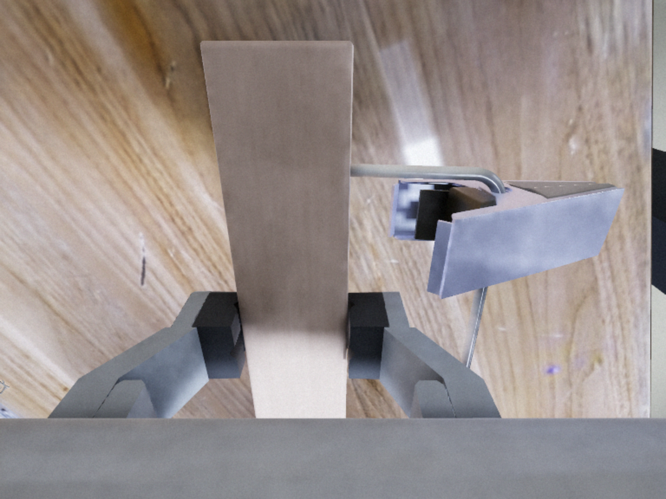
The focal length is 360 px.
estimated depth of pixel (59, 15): 15.2cm
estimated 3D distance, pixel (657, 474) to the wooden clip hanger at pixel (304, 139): 7.4cm
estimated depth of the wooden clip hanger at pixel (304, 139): 7.0cm
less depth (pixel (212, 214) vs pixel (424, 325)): Pixel (212, 214)
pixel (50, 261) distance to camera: 21.4cm
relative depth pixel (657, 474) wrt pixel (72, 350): -20.4cm
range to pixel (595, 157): 17.6cm
